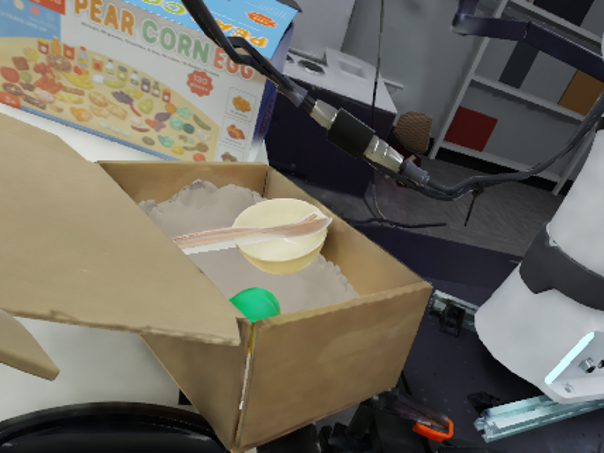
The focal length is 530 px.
How far is the spot at pixel [66, 422] from where the picture was taken?
13.5 inches
The spot at pixel [152, 363] farther than the spot at pixel [227, 48] by?
6.3 inches
Checking: how far is the spot at pixel [95, 373] from my camera right now?
16.4 inches
